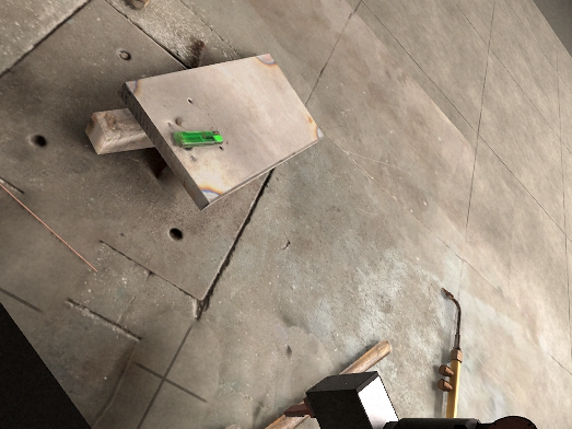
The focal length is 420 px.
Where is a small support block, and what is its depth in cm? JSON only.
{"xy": [108, 135], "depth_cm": 57.7}
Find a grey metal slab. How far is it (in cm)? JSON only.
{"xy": [231, 95], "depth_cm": 73.1}
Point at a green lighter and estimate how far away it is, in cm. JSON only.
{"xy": [183, 140], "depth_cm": 60.1}
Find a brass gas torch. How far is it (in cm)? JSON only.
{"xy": [451, 371], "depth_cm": 91.5}
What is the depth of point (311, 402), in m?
0.518
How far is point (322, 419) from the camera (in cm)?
51.2
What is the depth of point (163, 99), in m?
0.620
